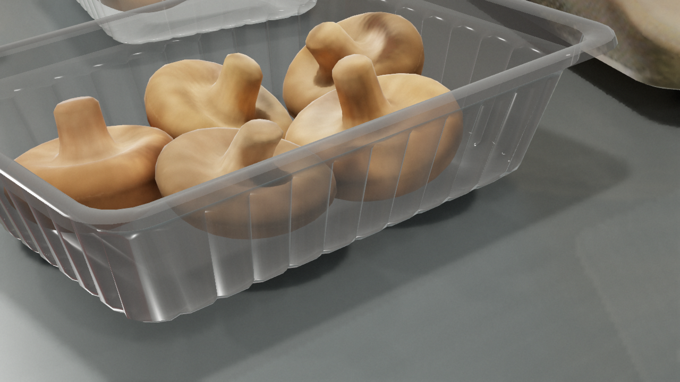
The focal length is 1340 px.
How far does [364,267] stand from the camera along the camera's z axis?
0.338m

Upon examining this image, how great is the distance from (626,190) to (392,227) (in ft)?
0.222

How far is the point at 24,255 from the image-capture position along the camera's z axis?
1.150ft

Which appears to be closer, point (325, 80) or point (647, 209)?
point (647, 209)

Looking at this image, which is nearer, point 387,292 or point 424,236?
point 387,292

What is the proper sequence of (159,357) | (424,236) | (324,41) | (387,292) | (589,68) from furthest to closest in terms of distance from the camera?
(589,68)
(324,41)
(424,236)
(387,292)
(159,357)

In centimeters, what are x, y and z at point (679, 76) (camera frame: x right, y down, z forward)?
(10.1, -3.4, 39.8)

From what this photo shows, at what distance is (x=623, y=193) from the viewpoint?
14.50 inches

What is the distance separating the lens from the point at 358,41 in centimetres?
40.6

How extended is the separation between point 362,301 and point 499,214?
0.187 feet

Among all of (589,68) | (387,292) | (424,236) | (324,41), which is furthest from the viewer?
(589,68)

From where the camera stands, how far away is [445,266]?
0.336 m

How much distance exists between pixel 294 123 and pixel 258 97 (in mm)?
20

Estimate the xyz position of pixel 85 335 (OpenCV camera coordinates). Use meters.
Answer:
(-0.060, 0.034, 0.314)

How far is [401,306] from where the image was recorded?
1.050 ft

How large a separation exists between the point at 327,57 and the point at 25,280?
0.371 feet

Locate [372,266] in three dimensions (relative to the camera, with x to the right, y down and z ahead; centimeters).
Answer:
(0.8, 1.9, 33.8)

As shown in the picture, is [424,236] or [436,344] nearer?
[436,344]

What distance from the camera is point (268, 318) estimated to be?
0.318 m

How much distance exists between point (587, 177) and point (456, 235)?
0.051 metres

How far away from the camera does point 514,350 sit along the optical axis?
301 mm

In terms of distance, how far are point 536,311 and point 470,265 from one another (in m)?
0.026

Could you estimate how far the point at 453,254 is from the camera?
342mm
